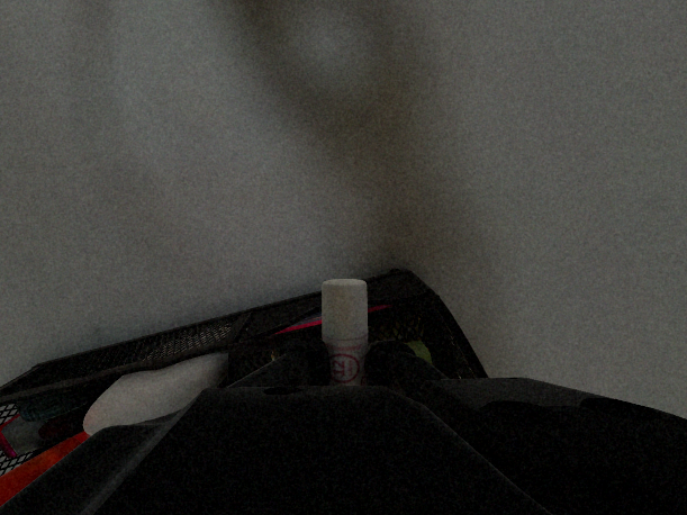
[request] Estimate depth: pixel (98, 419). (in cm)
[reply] 9.9 cm
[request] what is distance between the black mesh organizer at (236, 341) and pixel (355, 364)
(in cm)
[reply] 6.1 cm
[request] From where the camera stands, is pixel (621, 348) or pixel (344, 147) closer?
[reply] Pixel (344, 147)
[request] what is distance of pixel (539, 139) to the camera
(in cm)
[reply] 16.1 cm
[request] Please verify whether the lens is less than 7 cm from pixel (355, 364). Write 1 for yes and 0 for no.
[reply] 0
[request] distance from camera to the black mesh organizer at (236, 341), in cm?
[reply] 12.6 cm
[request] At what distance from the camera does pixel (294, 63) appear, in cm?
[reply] 14.4 cm
